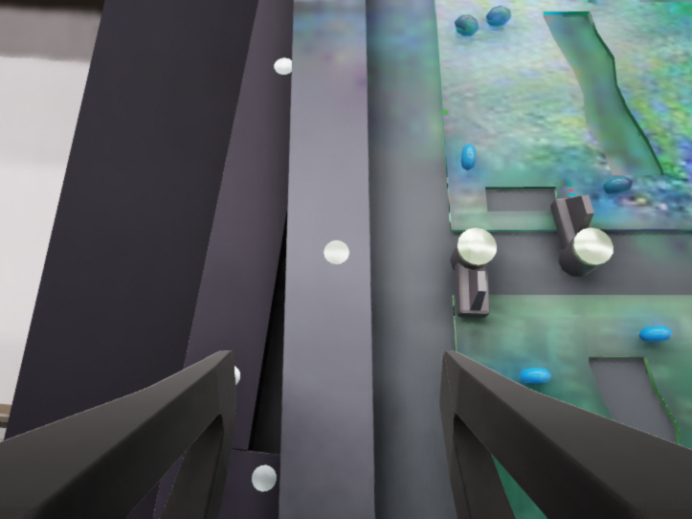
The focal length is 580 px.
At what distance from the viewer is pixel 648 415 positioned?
0.137m

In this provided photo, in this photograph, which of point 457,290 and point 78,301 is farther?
point 78,301

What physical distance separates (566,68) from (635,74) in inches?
0.76

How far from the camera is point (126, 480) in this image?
6.8cm

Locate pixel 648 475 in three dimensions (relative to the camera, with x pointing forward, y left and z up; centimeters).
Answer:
(5.8, -3.0, -2.1)

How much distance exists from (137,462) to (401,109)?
0.120 metres

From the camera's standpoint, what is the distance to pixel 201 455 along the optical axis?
110 millimetres

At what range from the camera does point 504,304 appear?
5.64 inches

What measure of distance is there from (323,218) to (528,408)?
0.077m

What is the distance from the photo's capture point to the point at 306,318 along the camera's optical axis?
0.136m

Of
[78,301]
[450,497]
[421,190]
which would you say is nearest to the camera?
[450,497]

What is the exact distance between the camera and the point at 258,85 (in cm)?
17.9

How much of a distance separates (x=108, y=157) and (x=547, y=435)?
233 millimetres

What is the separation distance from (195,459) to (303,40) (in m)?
0.112

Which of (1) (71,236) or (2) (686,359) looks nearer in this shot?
(2) (686,359)

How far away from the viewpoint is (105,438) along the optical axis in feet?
0.223

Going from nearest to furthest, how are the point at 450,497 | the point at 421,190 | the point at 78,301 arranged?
the point at 450,497 → the point at 421,190 → the point at 78,301

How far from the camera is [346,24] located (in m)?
0.162

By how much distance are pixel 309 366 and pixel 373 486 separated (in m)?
0.029

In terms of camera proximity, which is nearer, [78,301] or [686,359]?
[686,359]

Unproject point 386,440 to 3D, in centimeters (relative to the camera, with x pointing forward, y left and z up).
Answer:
(13.5, -0.9, -4.2)

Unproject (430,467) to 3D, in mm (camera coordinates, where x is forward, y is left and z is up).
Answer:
(133, -19, -47)

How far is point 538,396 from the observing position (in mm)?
87
